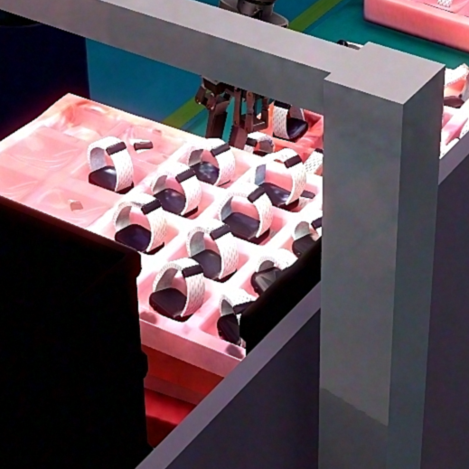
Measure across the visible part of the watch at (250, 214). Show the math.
Actual span ~ 6.6 cm
Endpoints: (229, 190), (269, 236)
Span in the image = sqrt((269 - 229)**2 + (236 - 190)**2) = 61 px
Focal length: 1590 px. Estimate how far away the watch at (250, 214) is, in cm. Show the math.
Distance = focal length * actual span / span in the image = 1590 * 6.6 / 61 = 172.0 cm
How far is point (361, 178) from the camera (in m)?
0.722
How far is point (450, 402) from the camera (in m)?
1.084
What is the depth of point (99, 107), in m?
1.867
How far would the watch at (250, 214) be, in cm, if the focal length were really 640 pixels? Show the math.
Distance = focal length * actual span / span in the image = 640 * 6.6 / 61 = 69.2 cm
